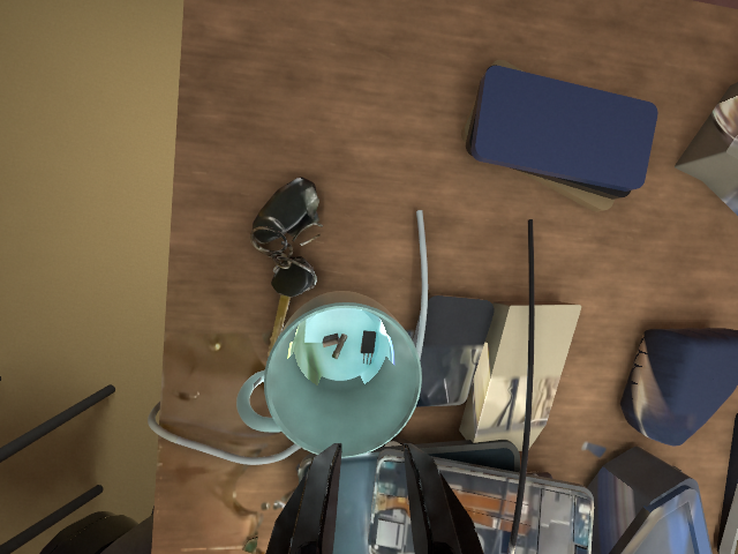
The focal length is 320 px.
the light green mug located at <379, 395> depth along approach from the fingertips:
8.1 cm.
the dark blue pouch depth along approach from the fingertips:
10.7 cm.
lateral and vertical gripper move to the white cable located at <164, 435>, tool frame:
Left by 15.4 cm, then down by 6.2 cm.
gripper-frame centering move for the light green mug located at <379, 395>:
Right by 0.6 cm, then down by 2.5 cm.
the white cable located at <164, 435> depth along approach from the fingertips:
8.9 cm.
